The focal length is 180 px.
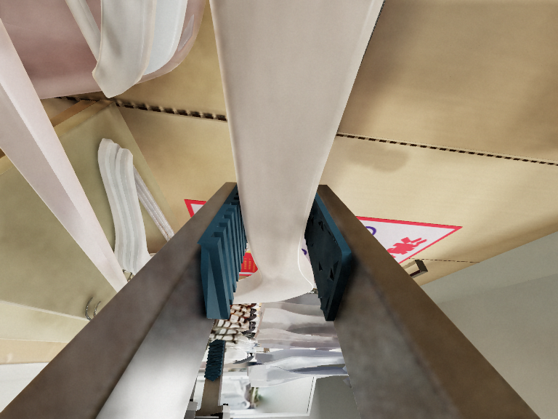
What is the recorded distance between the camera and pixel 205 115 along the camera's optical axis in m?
0.354

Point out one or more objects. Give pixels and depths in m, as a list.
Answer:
- hanger (124, 17): 0.104 m

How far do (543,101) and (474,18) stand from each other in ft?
0.806

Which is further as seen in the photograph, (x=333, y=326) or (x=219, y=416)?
(x=333, y=326)

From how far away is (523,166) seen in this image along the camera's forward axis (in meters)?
0.449

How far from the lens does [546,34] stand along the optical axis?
26.1 centimetres

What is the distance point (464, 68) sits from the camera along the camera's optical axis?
29.3 cm

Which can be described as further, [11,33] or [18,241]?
[18,241]

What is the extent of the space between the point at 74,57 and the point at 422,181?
27.30 inches

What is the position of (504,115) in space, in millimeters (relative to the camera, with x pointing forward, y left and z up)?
(351, -451, 188)

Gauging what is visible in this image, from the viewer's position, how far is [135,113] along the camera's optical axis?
0.351 metres

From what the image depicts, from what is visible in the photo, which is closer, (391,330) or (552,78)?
(391,330)

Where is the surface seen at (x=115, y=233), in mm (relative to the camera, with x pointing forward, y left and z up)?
(367, 342, -51)

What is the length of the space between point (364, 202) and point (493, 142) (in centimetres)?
29.7

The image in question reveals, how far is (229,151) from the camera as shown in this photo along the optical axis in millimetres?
417

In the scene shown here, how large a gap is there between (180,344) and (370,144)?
1.535 ft

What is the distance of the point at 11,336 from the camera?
0.680 meters

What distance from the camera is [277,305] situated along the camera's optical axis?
0.752 meters
